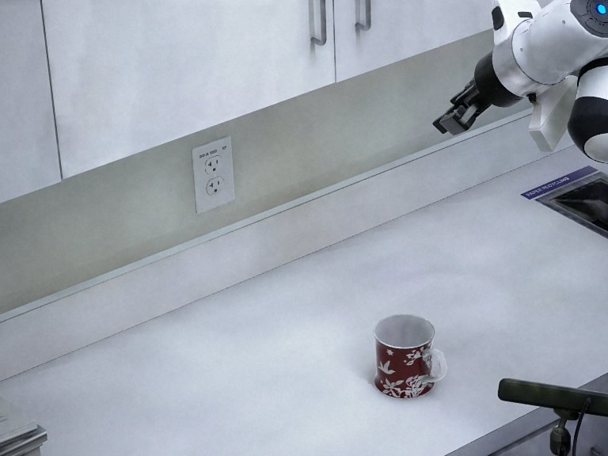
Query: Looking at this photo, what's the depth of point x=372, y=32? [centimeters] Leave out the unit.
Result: 249
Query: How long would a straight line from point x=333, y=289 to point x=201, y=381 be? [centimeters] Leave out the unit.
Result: 33
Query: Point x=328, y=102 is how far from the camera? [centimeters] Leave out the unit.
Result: 294
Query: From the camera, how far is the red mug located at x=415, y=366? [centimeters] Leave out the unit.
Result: 261
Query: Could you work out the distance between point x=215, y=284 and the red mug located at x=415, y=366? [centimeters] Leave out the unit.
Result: 45
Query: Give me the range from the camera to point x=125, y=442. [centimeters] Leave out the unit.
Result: 256
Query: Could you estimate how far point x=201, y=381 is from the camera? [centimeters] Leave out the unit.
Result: 269
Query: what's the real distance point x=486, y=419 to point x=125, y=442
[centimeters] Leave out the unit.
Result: 53
